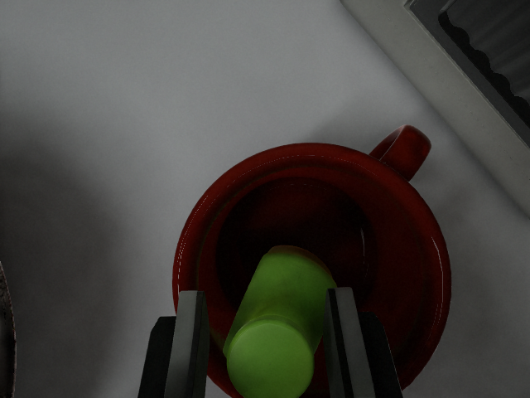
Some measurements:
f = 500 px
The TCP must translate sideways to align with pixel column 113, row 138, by 7.5 cm left.
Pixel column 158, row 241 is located 11.8 cm from the end effector's fingertips.
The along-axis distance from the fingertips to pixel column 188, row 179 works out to 10.8 cm.
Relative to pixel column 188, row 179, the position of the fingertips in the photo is lower.
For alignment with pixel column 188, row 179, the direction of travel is left.
